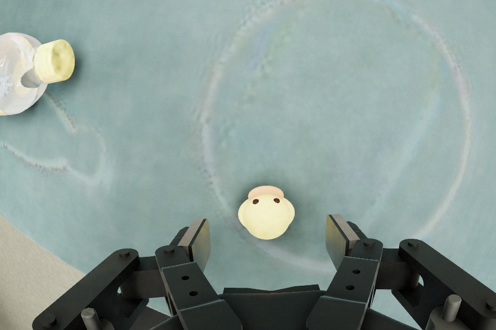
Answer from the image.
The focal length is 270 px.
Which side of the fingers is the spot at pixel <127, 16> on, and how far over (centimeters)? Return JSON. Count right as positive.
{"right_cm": -10.6}

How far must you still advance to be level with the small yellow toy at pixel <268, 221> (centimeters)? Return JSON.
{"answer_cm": 0.9}

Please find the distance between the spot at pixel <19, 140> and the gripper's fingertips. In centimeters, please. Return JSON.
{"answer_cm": 23.8}

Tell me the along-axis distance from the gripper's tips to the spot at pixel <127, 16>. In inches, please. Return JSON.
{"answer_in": 1.7}

